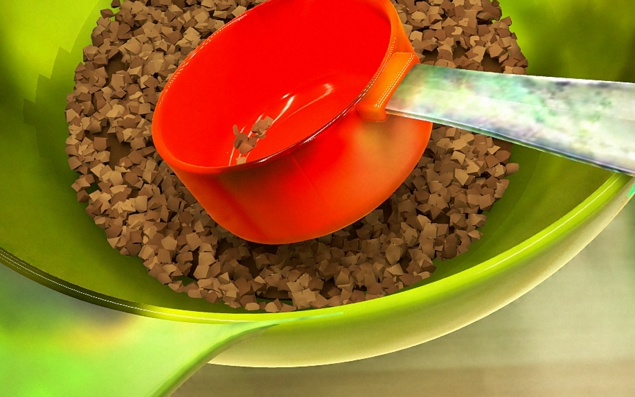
- depth reading for the point at (396, 111) (cm): 20.1
- the point at (563, 258) observed depth (cm): 18.2
- proximity winner the point at (156, 60) vs the point at (559, 102): point at (559, 102)
- depth reading for the measuring cup located at (338, 101) (cm): 26.2
- true distance the point at (499, 370) to the measuring cup located at (338, 101) (cm): 8.3
- distance the point at (396, 111) to the point at (473, 214) (cm): 5.6
